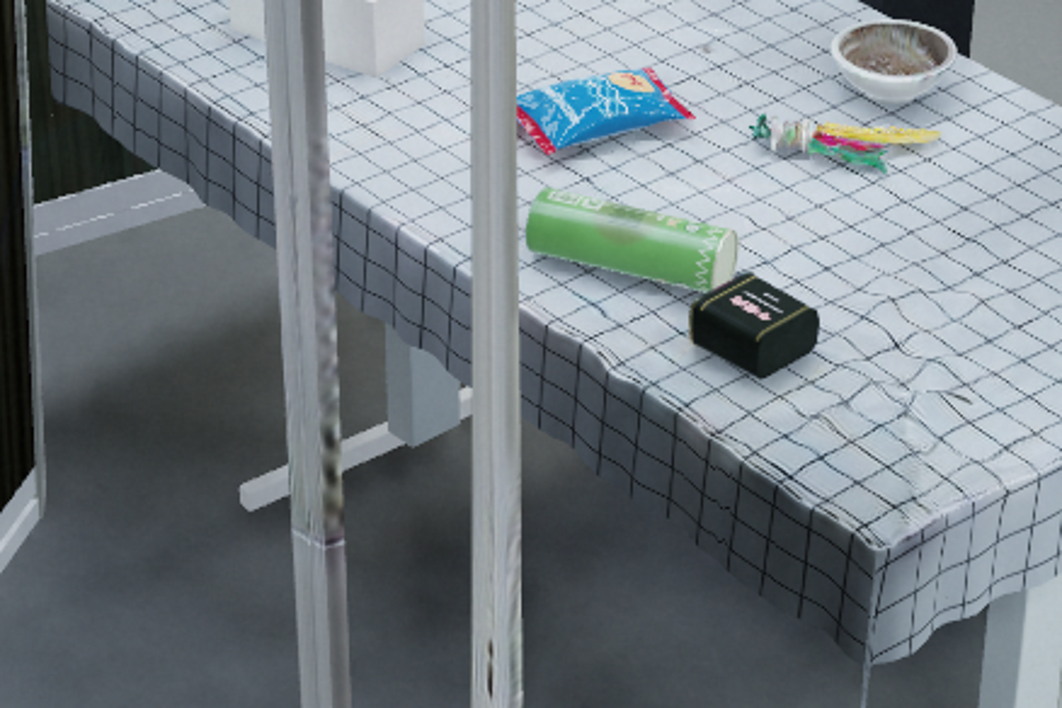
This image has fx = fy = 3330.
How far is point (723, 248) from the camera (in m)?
3.25
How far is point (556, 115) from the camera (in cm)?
349.7
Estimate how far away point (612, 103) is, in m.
3.50
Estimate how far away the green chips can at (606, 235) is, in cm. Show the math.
True size: about 20.6 cm
Edges: (533, 219), (736, 264)
Size in pixels = sqrt((736 - 533)^2 + (264 - 219)^2) = 208 px
Distance from the camera = focal length * true size / size in pixels = 3330 * 20.6 / 208 = 329.8 cm
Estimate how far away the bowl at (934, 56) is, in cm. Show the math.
True size: about 12.6 cm
Edges: (836, 61), (955, 61)
Size in pixels = 955 - 836 = 119 px
Distance from the camera = focal length * true size / size in pixels = 3330 * 12.6 / 119 = 352.6 cm
